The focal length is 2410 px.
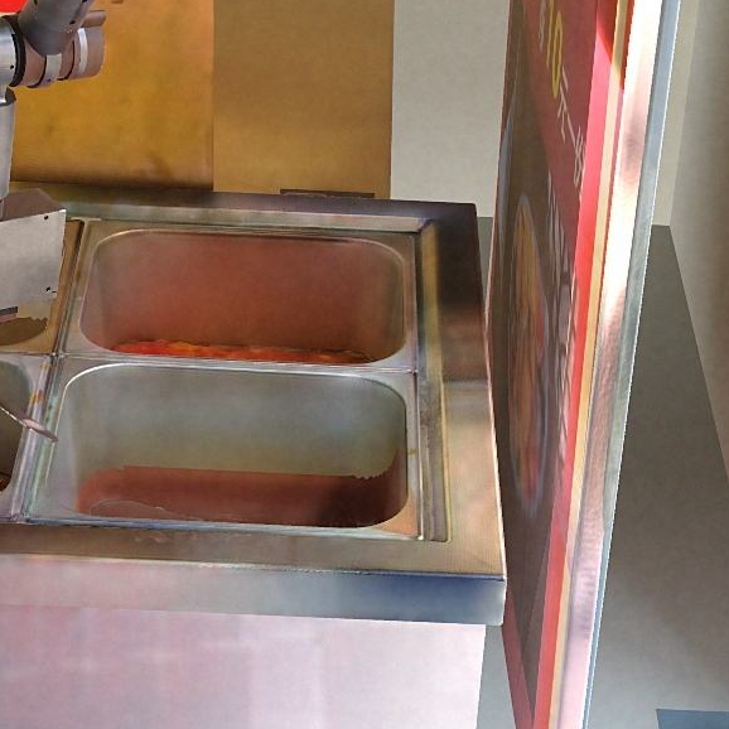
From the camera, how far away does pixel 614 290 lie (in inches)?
83.83

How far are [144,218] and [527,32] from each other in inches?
21.46

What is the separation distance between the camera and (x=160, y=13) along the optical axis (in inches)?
93.33

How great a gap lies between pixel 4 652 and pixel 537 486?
2.420 ft

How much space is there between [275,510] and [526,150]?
63.1cm

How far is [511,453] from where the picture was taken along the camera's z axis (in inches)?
108.95

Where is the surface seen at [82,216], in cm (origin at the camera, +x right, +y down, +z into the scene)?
(-28.3, -14.9, 242.3)

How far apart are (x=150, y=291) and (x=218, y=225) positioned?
96 mm

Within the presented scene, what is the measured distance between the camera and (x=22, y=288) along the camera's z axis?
1983mm

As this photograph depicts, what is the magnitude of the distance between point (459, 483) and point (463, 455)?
0.142 feet

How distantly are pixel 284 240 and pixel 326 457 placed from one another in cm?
28.4

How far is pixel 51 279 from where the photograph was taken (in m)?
1.998

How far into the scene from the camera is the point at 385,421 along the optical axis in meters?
2.183

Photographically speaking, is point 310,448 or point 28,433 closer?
point 28,433

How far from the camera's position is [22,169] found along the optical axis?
2.466 metres

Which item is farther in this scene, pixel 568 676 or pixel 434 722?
pixel 568 676

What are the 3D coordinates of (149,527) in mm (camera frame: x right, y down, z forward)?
(-174, 132, 1958)

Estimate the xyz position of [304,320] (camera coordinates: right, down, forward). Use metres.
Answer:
(-0.061, -0.044, 2.444)

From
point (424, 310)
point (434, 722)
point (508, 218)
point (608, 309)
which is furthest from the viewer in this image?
point (508, 218)

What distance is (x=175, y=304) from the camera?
95.88 inches

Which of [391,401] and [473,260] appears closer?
[391,401]

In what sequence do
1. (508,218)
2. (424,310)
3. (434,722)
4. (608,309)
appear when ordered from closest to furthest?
(434,722)
(608,309)
(424,310)
(508,218)

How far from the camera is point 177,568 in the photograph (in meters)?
1.907
